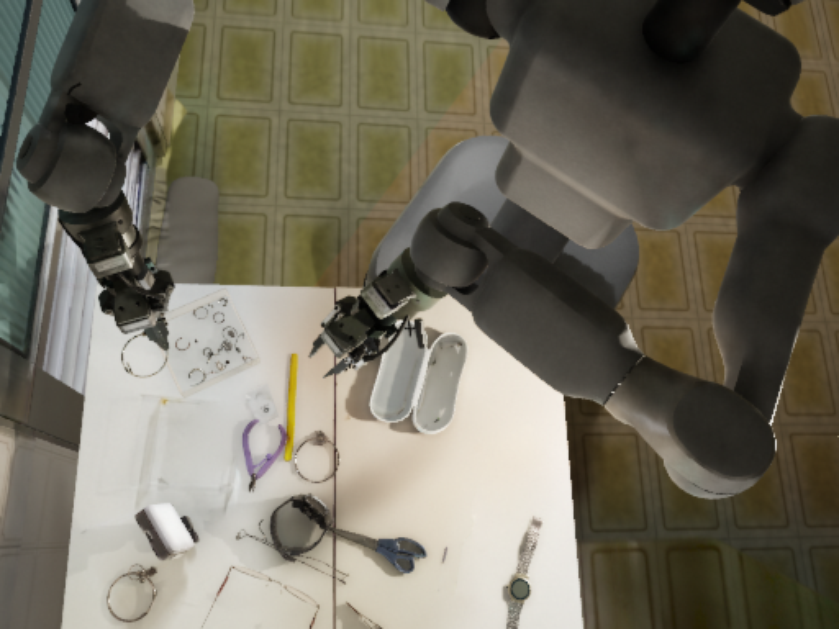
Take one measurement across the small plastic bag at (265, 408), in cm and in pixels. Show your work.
Physical size ≈ 5.3 cm
Edge pixels: (255, 389), (271, 420)
Size in pixels = sqrt((271 - 255)^2 + (420 - 389)^2) = 35 px
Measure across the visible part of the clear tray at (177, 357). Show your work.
Physical size ≈ 12.8 cm
Edge pixels: (186, 304), (222, 381)
Size in pixels = sqrt((222 - 186)^2 + (381 - 304)^2) = 85 px
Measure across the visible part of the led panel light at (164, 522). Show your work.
Physical size ≈ 7.5 cm
Edge pixels: (154, 504), (183, 555)
Size in pixels = sqrt((183 - 154)^2 + (555 - 504)^2) = 59 px
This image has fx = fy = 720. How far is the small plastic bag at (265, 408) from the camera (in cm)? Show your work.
Depth = focal length * physical size / size in pixels = 720 * 5.3 / 35 = 109.0 cm
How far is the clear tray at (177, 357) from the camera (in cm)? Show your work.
Depth = focal length * physical size / size in pixels = 720 * 12.8 / 85 = 108.4 cm
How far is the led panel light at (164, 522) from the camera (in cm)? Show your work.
Depth = focal length * physical size / size in pixels = 720 * 7.5 / 59 = 91.5 cm
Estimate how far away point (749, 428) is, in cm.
67.5
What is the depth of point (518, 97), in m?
0.862
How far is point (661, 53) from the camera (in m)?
0.760
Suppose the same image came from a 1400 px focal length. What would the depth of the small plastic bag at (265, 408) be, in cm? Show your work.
Depth = focal length * physical size / size in pixels = 1400 * 5.3 / 35 = 212.0 cm
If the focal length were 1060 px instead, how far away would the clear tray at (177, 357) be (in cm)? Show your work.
Depth = focal length * physical size / size in pixels = 1060 * 12.8 / 85 = 159.6 cm
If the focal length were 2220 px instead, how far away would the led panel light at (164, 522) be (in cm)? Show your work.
Depth = focal length * physical size / size in pixels = 2220 * 7.5 / 59 = 282.2 cm
